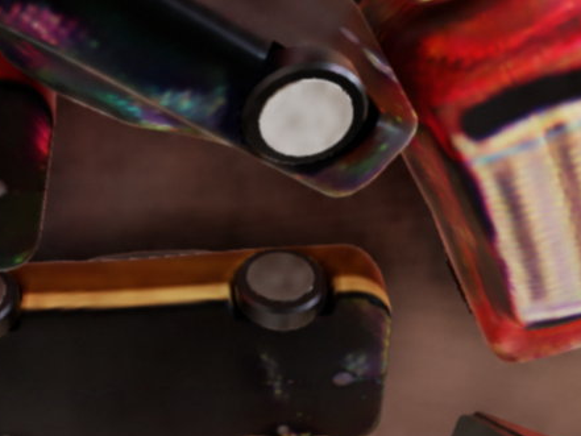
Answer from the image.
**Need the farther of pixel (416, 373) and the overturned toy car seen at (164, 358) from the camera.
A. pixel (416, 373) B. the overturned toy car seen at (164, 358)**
A

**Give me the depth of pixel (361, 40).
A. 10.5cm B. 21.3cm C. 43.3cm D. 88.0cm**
A

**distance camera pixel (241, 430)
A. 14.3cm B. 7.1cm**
A

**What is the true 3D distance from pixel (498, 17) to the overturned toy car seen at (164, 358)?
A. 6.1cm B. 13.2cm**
A

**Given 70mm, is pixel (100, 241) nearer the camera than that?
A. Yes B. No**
B

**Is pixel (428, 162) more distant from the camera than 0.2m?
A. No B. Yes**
A

